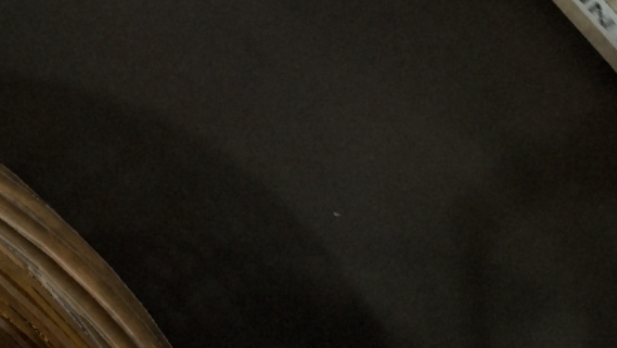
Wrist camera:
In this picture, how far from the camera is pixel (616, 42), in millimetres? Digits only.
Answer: 191
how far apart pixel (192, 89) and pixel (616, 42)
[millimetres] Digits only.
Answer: 77
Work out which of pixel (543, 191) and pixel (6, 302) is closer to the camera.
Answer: pixel (6, 302)
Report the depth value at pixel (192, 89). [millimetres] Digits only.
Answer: 207
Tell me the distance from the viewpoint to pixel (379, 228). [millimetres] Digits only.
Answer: 207
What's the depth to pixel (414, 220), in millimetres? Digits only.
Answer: 207
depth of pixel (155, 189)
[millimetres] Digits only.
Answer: 206
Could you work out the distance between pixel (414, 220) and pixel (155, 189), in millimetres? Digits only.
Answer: 48
